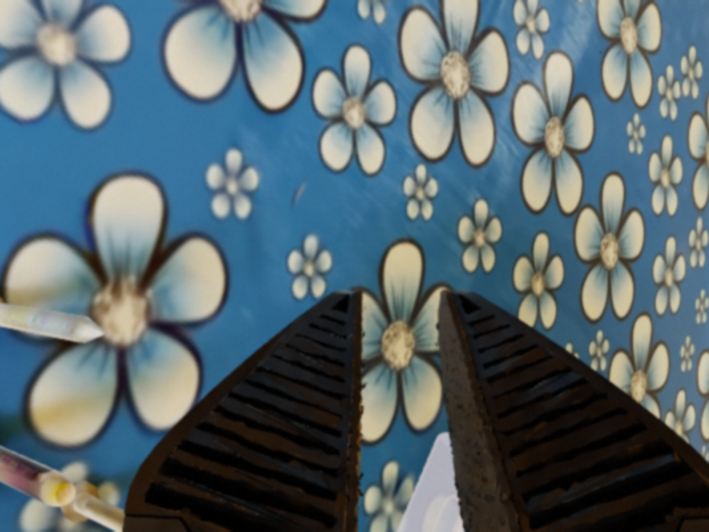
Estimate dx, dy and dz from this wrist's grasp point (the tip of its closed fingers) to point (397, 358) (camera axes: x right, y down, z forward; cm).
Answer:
(0.6, 2.3, 13.0)

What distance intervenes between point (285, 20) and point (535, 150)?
0.129 meters

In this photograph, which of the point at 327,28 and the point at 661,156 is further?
the point at 661,156

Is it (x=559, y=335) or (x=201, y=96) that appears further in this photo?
(x=559, y=335)

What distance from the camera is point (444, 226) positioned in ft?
0.944

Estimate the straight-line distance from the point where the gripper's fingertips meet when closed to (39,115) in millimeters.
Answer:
95

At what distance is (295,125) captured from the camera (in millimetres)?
238

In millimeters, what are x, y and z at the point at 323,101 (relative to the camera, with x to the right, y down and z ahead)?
(-9, -47, 245)

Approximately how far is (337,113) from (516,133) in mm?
93

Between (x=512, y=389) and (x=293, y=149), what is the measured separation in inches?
5.40

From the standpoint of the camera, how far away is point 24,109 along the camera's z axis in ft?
0.597

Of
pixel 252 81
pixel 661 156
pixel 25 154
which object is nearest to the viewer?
pixel 25 154

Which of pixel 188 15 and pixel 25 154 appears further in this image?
pixel 188 15

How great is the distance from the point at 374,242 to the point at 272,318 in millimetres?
46

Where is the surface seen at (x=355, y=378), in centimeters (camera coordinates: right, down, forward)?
(0.0, 1.5, 11.7)

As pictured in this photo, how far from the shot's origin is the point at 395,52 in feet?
0.875

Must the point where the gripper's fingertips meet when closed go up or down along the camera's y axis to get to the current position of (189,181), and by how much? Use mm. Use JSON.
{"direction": "up", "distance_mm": 27}

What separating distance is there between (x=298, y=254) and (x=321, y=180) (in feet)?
0.075

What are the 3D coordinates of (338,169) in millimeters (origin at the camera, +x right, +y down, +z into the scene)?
(-5, -28, 251)

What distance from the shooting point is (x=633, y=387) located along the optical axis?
1.284ft

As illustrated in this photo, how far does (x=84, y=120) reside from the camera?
0.630 ft

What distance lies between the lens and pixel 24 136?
0.598 feet

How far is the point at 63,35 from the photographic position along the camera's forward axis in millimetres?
188

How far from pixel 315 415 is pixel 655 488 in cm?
4.2

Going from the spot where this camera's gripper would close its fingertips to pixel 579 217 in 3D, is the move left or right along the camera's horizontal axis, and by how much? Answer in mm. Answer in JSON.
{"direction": "right", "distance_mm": 83}

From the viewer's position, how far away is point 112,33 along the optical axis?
19.6cm

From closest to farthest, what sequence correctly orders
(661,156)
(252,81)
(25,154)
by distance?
1. (25,154)
2. (252,81)
3. (661,156)
